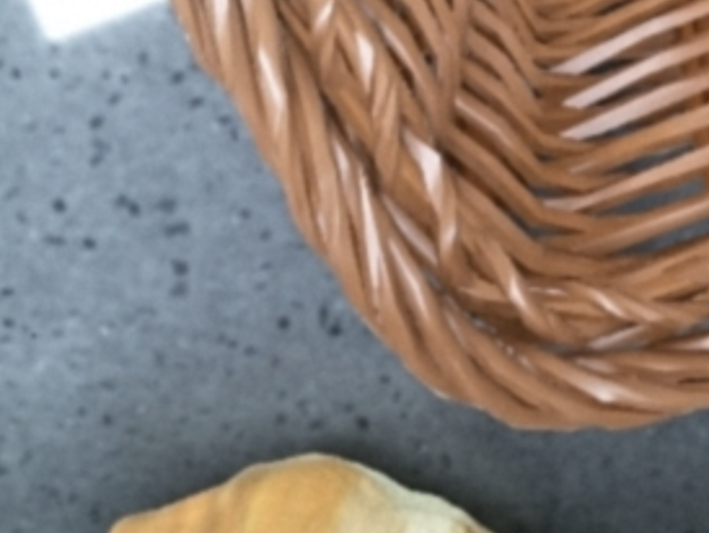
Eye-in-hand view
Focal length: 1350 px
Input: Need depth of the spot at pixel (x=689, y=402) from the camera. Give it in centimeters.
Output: about 13.8cm
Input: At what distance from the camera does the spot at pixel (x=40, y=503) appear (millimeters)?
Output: about 210mm
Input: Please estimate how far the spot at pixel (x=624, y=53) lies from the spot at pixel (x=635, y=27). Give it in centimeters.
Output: about 0.5cm
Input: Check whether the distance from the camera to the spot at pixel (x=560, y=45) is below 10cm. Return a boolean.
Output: false
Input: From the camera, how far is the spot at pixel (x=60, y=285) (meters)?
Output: about 0.197m
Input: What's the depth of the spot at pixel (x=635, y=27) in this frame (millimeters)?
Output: about 167mm
